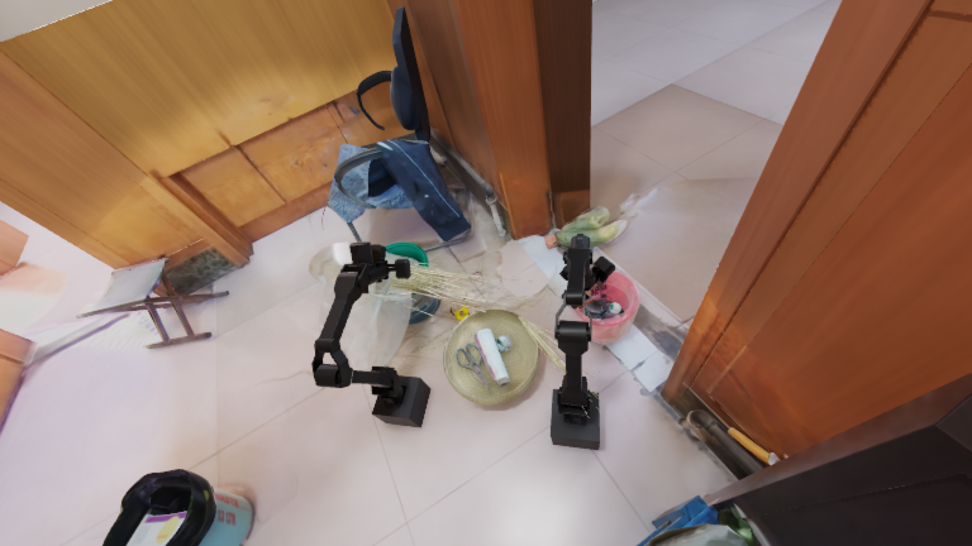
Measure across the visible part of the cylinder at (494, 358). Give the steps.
Actual size: about 22.1 cm
Endpoints: (480, 329), (507, 384)
Apparent size = sqrt((507 - 480)^2 + (384 - 329)^2) = 61 px
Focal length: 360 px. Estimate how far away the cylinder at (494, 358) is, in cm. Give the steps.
Distance = focal length * actual size / apparent size = 360 * 22.1 / 61 = 130.4 cm
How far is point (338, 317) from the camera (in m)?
0.918
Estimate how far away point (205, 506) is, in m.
1.009
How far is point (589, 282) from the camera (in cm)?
108.3
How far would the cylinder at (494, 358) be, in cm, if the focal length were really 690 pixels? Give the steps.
Distance = focal length * actual size / apparent size = 690 * 22.1 / 61 = 250.0 cm
